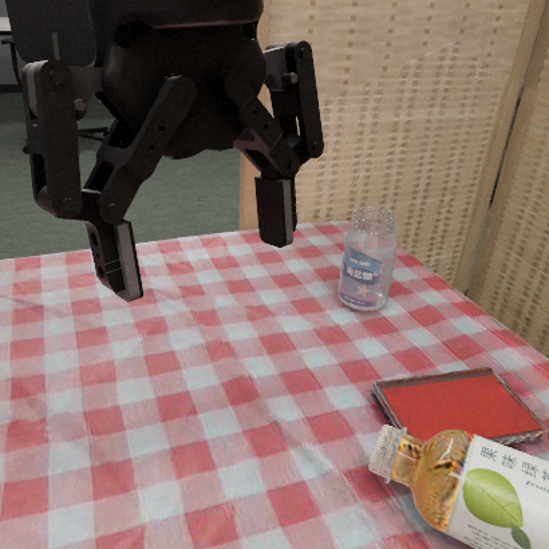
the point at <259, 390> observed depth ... 48.6 cm.
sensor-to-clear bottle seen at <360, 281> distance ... 59.0 cm.
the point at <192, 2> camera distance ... 19.3 cm.
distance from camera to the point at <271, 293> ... 63.9 cm.
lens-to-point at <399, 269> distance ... 70.6 cm.
